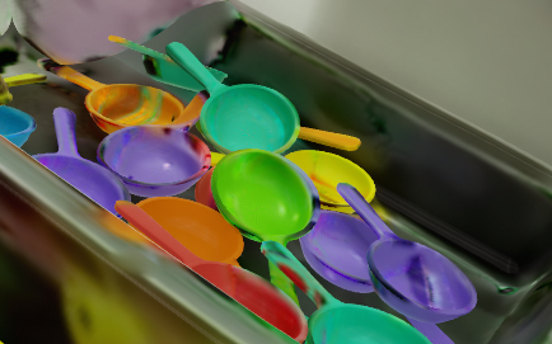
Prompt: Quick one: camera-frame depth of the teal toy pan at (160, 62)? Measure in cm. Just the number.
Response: 38.6

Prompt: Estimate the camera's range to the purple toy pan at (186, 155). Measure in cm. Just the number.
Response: 34.5

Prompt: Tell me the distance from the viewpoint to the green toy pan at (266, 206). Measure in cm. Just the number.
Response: 33.0

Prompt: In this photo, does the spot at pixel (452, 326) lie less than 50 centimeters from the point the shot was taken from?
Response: yes

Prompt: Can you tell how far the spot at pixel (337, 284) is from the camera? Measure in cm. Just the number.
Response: 31.6

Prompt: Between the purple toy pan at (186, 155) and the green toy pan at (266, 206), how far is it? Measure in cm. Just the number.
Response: 4.1

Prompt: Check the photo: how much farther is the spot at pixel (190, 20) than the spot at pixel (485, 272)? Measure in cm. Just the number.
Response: 6.4

